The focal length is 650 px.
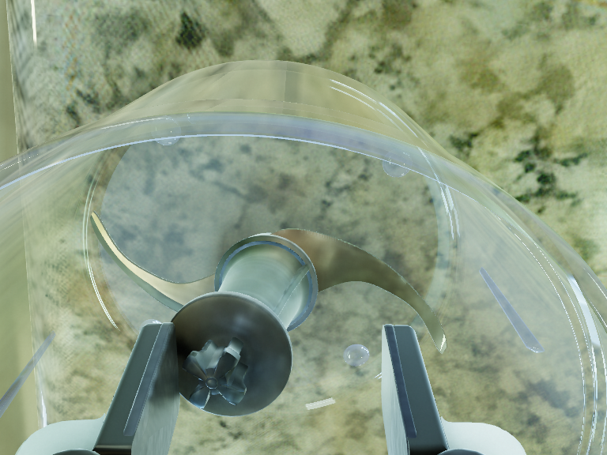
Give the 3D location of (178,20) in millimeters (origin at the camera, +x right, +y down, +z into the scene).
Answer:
(-34, -56, 178)

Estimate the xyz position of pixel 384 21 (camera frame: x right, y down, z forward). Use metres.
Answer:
(0.022, -0.056, 0.179)

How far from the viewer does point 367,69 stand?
0.184m

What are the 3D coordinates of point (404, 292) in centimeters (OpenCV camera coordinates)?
(2.8, 1.8, 18.1)

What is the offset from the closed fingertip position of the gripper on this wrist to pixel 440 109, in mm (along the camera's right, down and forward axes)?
(45, -62, 50)

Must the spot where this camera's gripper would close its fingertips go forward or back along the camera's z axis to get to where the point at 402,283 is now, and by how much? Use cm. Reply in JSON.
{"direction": "forward", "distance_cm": 4.2}

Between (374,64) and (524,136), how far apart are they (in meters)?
0.050

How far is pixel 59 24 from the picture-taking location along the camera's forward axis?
0.585 ft

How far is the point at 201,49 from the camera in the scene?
181mm

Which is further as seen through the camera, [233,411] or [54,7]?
[54,7]

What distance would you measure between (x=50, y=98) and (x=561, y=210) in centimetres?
15.6

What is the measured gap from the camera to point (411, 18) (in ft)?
0.586

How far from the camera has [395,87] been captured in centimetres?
18.6

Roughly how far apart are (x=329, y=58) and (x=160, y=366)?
0.336 ft

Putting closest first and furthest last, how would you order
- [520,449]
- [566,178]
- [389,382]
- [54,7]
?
[520,449], [389,382], [54,7], [566,178]

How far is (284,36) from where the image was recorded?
0.180 metres

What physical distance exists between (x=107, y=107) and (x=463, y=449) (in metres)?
0.139

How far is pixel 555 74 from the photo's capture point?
185 millimetres

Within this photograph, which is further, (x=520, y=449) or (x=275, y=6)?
(x=275, y=6)

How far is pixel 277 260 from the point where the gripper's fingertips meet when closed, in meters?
0.039

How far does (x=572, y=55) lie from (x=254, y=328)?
0.395 ft

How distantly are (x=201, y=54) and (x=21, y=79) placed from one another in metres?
0.052

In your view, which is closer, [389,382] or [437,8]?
[389,382]

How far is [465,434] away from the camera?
0.105 metres

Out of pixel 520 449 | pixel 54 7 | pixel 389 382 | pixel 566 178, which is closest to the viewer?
pixel 520 449

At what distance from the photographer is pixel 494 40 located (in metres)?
0.181

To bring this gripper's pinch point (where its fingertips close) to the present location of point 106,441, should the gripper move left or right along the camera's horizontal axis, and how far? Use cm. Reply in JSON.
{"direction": "left", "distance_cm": 2.5}
